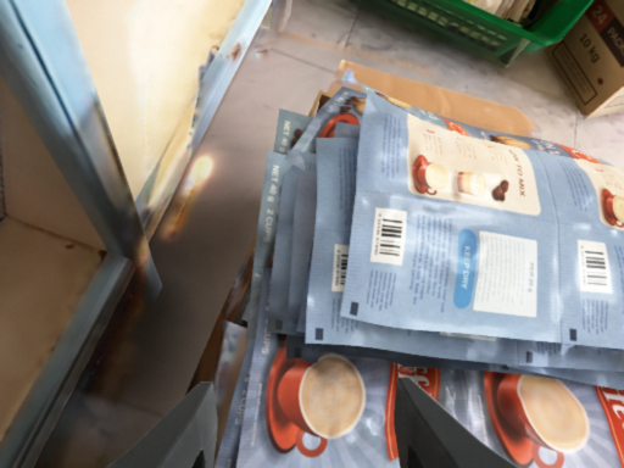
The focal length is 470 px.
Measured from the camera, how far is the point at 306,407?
0.261m

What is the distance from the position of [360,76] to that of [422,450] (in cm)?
49.3

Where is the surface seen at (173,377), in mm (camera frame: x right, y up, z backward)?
(-174, -180, -593)

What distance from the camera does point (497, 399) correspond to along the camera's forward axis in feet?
0.884

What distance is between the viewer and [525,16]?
0.836m

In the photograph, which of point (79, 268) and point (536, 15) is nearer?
point (79, 268)

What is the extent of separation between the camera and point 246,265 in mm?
420

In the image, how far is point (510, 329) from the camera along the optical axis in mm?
257

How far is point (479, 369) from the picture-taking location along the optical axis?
0.906 feet

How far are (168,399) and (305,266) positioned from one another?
14.95 inches

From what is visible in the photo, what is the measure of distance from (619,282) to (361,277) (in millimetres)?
152

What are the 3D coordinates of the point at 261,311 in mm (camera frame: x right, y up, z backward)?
(-32, -49, -298)

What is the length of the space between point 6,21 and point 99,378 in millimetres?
475

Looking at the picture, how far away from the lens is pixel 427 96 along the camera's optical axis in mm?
535

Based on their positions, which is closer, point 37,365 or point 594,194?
point 594,194

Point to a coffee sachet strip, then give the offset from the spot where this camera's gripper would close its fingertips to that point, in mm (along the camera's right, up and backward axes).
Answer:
[484,207], offset (102, 55, -162)

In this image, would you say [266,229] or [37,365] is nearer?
[266,229]

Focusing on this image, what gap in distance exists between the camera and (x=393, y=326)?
25.0cm
